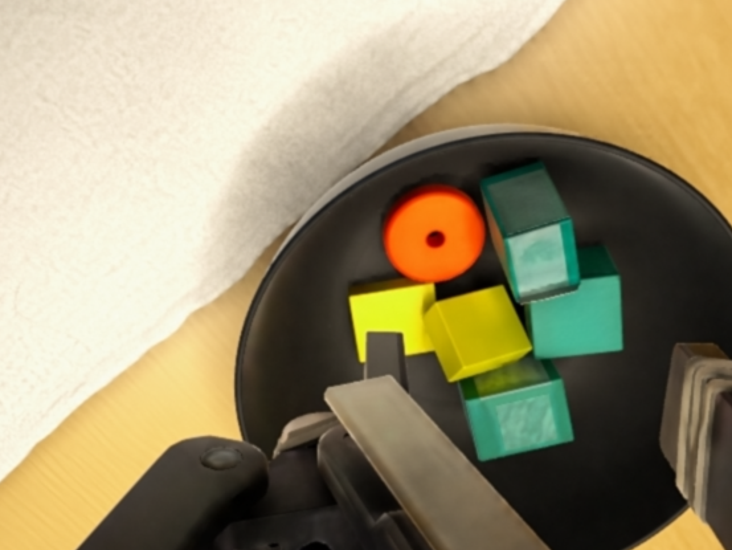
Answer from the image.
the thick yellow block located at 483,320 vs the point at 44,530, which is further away The point at 44,530
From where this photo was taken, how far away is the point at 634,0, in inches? 12.3 inches
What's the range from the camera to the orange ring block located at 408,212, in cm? 32.3 centimeters
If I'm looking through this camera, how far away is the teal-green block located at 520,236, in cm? 29.7 centimeters
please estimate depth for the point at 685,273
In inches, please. 12.8 inches
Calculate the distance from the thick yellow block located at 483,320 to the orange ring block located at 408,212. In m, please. 0.048 meters
